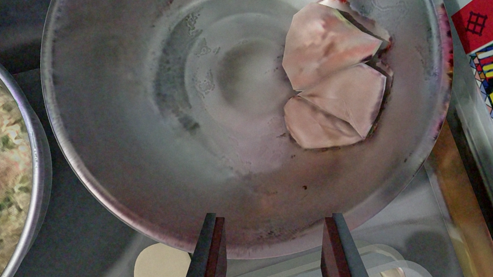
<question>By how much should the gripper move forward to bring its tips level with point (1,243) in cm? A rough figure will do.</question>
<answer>13 centimetres</answer>
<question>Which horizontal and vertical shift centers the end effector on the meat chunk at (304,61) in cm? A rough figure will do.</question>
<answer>right: 4 centimetres; up: 2 centimetres</answer>
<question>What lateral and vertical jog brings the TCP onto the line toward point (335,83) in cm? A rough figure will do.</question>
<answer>right: 6 centimetres; up: 0 centimetres</answer>
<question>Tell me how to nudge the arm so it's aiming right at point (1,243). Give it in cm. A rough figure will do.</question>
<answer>left: 23 centimetres; down: 12 centimetres</answer>
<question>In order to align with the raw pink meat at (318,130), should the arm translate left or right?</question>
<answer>right</answer>
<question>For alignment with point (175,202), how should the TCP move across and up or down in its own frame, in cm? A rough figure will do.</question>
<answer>left: 7 centimetres; down: 7 centimetres</answer>
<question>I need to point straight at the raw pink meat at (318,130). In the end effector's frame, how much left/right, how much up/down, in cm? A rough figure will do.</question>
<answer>right: 5 centimetres; down: 5 centimetres</answer>
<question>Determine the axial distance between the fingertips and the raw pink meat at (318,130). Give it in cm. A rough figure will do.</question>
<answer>19 centimetres</answer>
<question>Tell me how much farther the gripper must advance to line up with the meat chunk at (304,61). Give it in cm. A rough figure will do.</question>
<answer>21 centimetres</answer>
